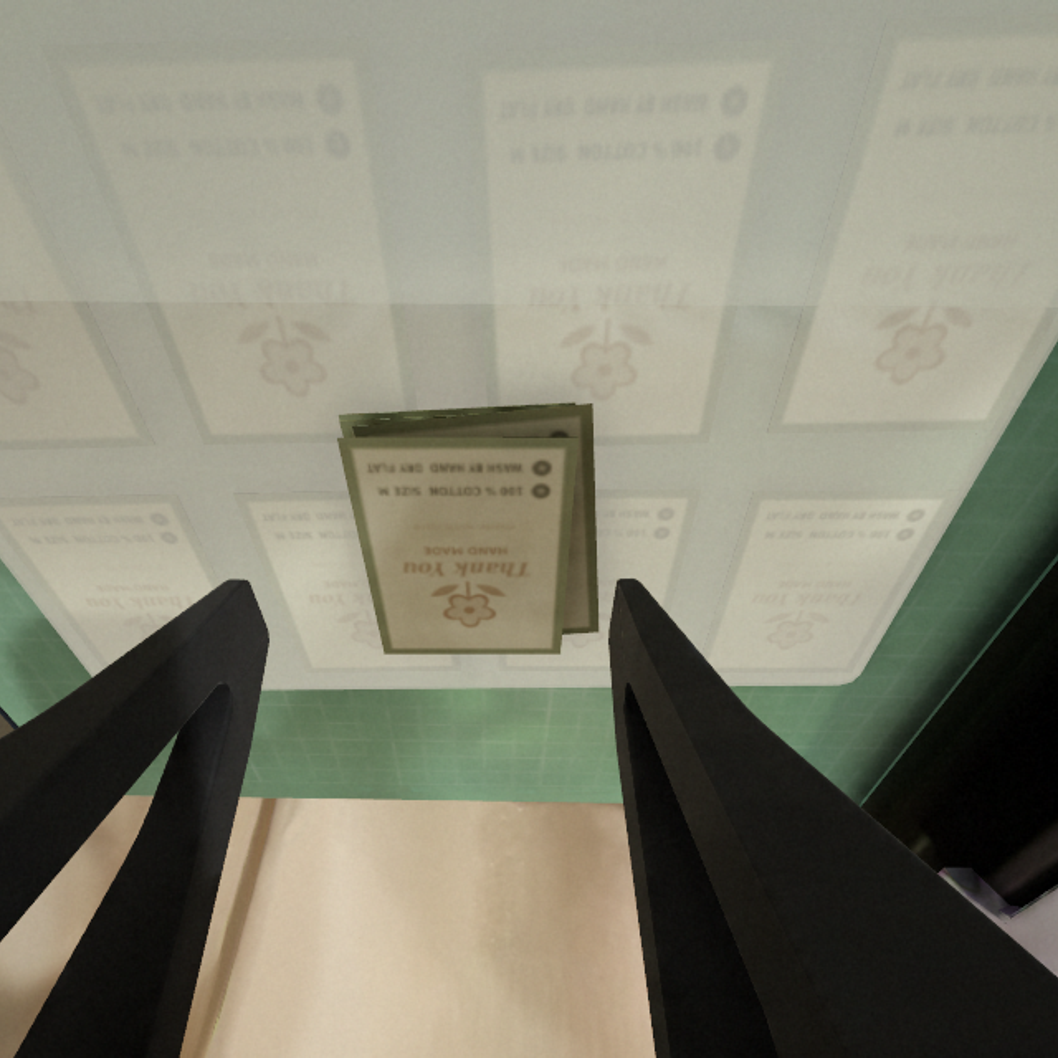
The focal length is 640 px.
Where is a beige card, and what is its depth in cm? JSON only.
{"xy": [490, 587], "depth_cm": 14.4}
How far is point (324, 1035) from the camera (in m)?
0.421
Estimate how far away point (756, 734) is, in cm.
6.0
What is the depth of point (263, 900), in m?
0.473
